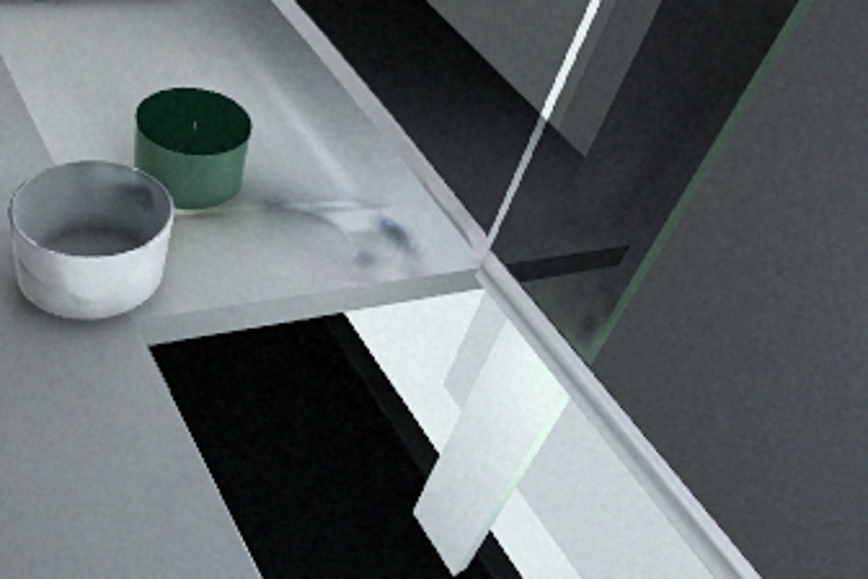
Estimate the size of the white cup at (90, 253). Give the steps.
Physical span ≈ 10.3 cm
Endpoints: (90, 160), (90, 317)
Apparent span = 317 - 160 = 157 px
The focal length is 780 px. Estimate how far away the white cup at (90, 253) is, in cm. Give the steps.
Distance from the camera = focal length · physical span / apparent span = 780 · 10.3 / 157 = 51.2 cm
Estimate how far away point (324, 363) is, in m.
1.313
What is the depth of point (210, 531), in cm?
42.3
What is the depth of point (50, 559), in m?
0.387
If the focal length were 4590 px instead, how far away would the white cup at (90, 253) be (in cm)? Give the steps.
Distance from the camera = focal length · physical span / apparent span = 4590 · 10.3 / 157 = 301.1 cm
